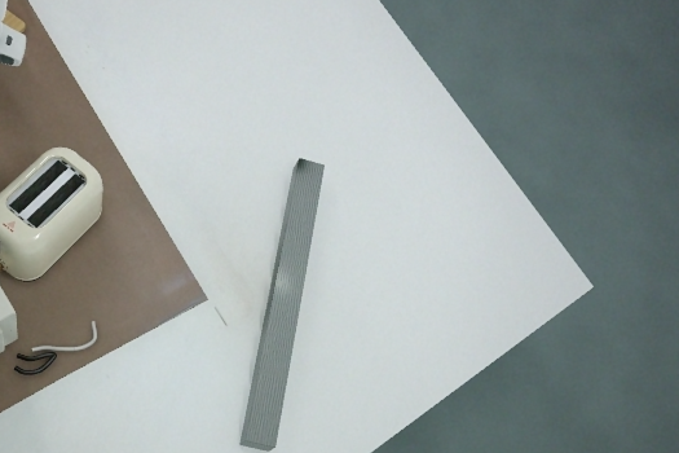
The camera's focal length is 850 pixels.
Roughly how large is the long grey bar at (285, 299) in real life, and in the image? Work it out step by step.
Physical size ≈ 62.1 cm
Endpoints: (257, 448), (312, 161)
Size in the image = √((312 − 257)² + (448 − 161)²) = 292 px
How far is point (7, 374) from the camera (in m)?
1.561
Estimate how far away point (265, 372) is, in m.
1.647
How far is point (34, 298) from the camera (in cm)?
163.2
